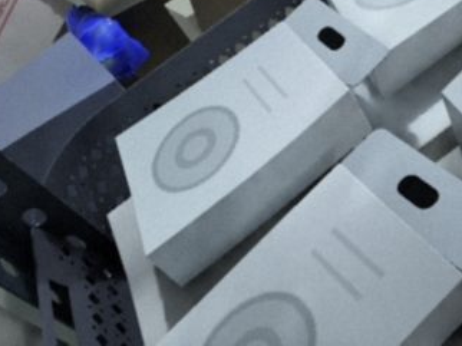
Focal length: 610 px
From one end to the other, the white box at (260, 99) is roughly 13 centimetres.
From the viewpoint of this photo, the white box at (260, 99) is 29 centimetres away.
